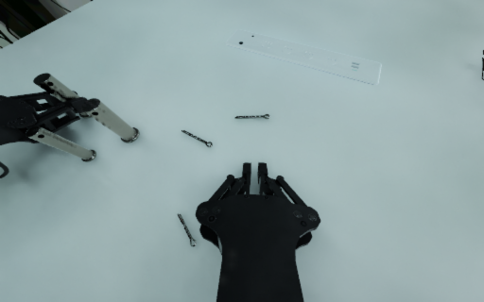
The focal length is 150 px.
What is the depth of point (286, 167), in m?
0.195
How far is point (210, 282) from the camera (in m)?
0.146
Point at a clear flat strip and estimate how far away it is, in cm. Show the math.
Position in the image: (342, 61)
Opposite edges: (229, 37), (379, 74)
Span in the image = √((379 - 229)² + (74 - 37)²) = 154 px
Actual span ≈ 28.9 cm
Depth = focal length × actual span / span in the image = 150 × 28.9 / 154 = 28.1 cm
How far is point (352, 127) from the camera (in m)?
0.218
